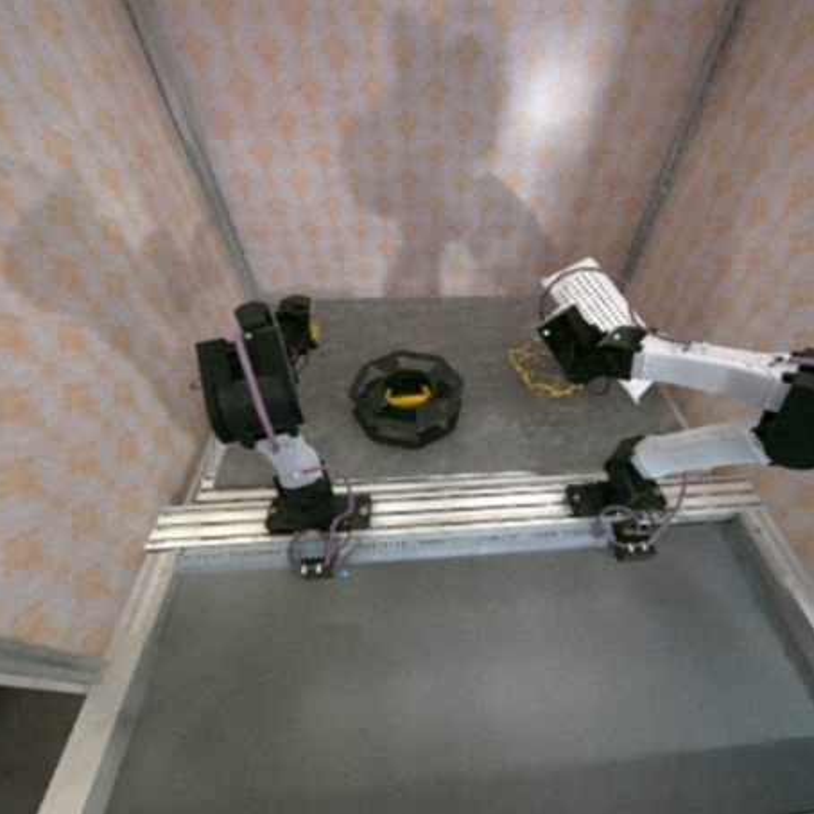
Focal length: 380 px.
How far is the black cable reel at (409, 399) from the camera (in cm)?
88.6
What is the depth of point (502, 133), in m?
0.939
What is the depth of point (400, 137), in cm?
93.2
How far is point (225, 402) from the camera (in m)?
0.403
